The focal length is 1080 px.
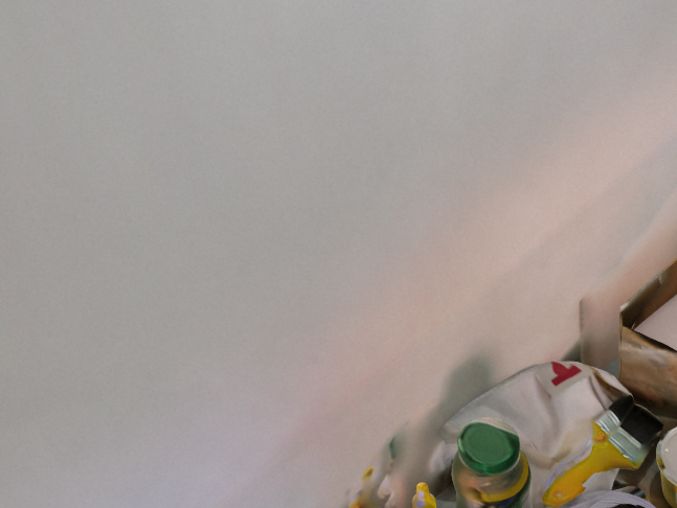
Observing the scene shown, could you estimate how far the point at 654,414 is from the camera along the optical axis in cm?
182.1

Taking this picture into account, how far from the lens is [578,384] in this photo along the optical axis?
1.819 meters

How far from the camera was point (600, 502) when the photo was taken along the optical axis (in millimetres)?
1702

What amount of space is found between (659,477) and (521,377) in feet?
0.845

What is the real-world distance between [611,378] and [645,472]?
5.99 inches

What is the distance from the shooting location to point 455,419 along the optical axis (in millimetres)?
1727

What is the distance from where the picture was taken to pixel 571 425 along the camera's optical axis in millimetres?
1782

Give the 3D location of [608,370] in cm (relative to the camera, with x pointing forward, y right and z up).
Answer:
(197.2, 47.1, -20.1)

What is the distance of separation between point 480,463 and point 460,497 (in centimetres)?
8.9

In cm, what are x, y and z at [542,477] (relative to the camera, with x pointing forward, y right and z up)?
(172.9, 31.0, -34.0)

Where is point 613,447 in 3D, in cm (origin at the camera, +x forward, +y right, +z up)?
(176.5, 42.7, -30.0)

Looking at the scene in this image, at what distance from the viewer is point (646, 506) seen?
1.696 metres

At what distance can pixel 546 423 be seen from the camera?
1774mm

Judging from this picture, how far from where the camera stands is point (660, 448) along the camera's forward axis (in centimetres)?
171.9

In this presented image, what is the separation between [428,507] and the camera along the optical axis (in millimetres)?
1585
